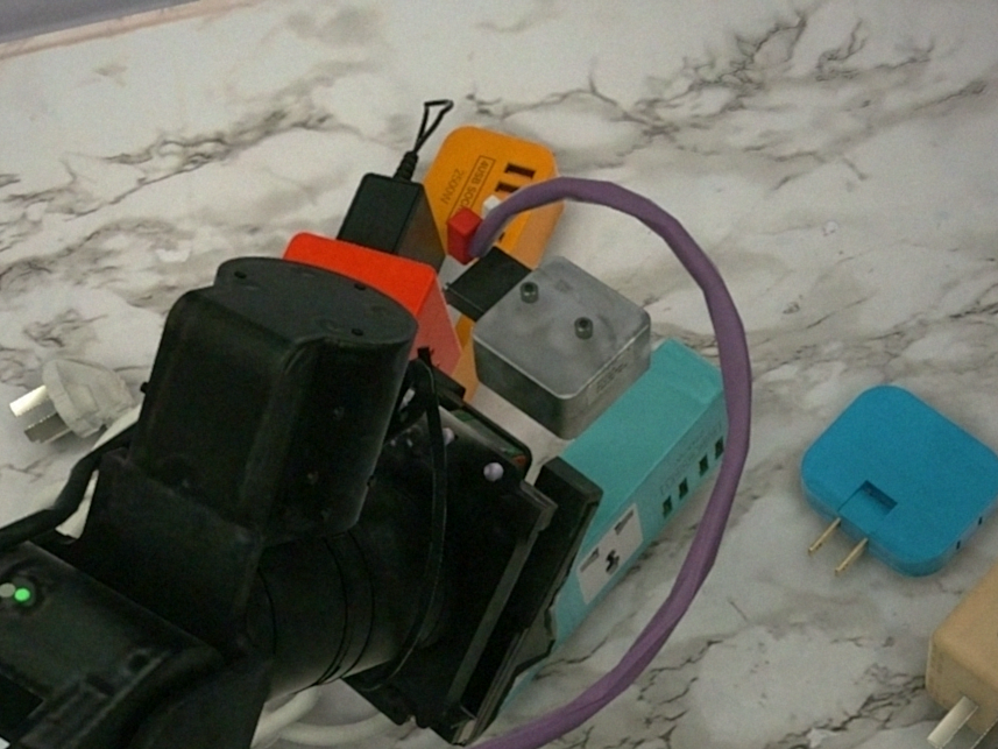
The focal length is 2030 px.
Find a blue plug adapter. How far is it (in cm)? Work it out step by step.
Position in the image: (925, 450)
Edges: (823, 432), (957, 554)
Apparent size = sqrt((957 - 823)^2 + (554 - 432)^2) = 181 px
Physical size ≈ 6.7 cm
Distance from the camera = focal length * physical size / apparent size = 2030 * 6.7 / 181 = 75.1 cm
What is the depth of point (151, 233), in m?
0.878
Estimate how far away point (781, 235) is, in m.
0.826
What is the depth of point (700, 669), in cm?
74.7
